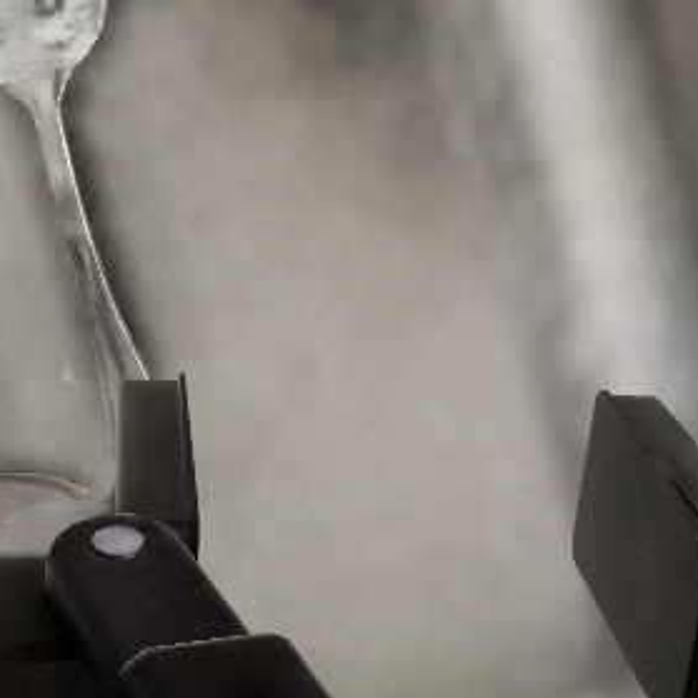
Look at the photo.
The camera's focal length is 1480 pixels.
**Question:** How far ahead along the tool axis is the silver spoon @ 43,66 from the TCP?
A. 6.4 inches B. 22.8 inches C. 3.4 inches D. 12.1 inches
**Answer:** A.

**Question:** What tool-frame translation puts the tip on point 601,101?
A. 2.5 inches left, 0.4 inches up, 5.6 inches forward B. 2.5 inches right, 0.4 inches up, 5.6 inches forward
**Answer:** B.

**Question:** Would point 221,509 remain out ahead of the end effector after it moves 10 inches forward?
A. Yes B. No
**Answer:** B.

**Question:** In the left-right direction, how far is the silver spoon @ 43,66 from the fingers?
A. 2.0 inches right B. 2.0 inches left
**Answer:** B.

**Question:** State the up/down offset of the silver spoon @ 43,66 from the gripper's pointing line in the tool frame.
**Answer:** 0.5 inches up.

